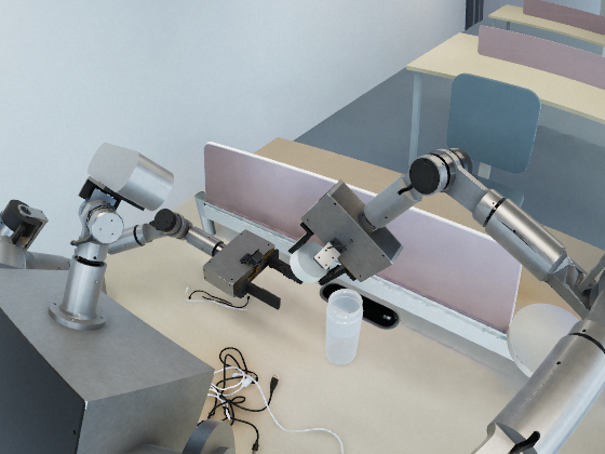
[request] Given point x=461, y=122 and the grey divider rail at x=465, y=320, return the one closer to the camera.
A) point x=461, y=122
B) the grey divider rail at x=465, y=320
[reply] B) the grey divider rail at x=465, y=320
[request] Estimate the camera's range to the clear plastic container at x=339, y=329.
A) 79.2 cm
B) 51.1 cm
C) 33.0 cm
D) 122.7 cm
[reply] A) 79.2 cm
[request] Check whether the distance from the camera to point x=483, y=326 is below 100 cm.
A) Yes
B) No
[reply] A) Yes
[request] Calculate the distance from point x=325, y=288 to the grey divider rail at x=465, y=320.
A) 36.7 cm
B) 54.5 cm
[reply] A) 36.7 cm
[request] Compute the depth of point x=325, y=288 in camera coordinates.
A) 105.1 cm
B) 344.6 cm
C) 190.3 cm
[reply] A) 105.1 cm
[request] How far does the camera sit from point x=144, y=369?
A) 127.5 cm
B) 36.8 cm
C) 68.5 cm
[reply] B) 36.8 cm
[request] How far apart are point x=461, y=122 and the clear plastic container at x=339, y=329 in real space, point to point?
A) 281.5 cm
B) 144.9 cm
[reply] B) 144.9 cm
[request] Less than 52 cm between the lens and point x=2, y=379?
A) No
B) Yes
[reply] B) Yes
